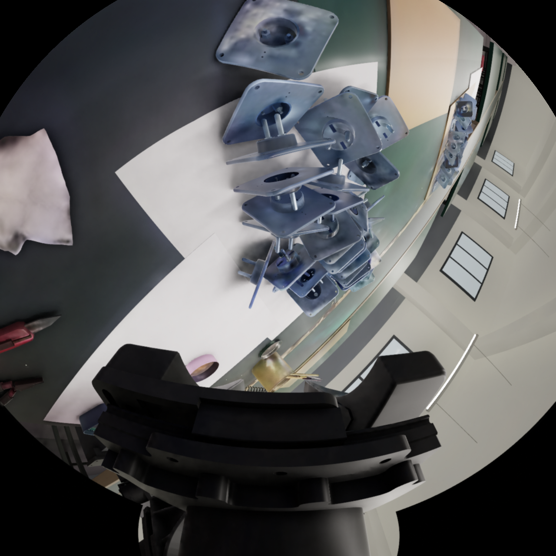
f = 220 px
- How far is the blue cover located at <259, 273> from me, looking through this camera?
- Roughly 23.7 cm.
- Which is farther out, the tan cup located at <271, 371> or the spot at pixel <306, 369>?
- The spot at pixel <306, 369> lies farther out.
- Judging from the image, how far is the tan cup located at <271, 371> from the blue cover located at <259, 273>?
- Roughly 36.3 cm.
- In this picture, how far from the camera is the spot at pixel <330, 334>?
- Roughly 101.4 cm.
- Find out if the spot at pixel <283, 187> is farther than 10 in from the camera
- No
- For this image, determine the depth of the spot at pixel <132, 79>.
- Looks like 7.1 cm.
